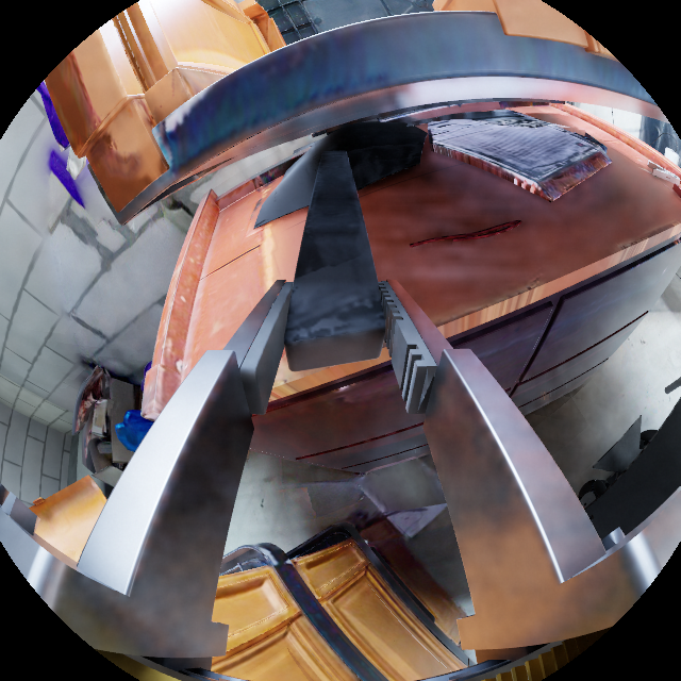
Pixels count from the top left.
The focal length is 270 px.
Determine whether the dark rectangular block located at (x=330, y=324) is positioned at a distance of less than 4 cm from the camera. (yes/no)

no

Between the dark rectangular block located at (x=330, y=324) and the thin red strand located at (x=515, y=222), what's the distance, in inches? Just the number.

7.5

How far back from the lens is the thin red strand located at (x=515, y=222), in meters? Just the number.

0.170

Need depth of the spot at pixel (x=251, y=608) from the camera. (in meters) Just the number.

0.122

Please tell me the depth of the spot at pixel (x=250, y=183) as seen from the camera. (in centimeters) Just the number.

38.3

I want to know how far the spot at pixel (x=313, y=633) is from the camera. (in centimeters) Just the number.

13.2

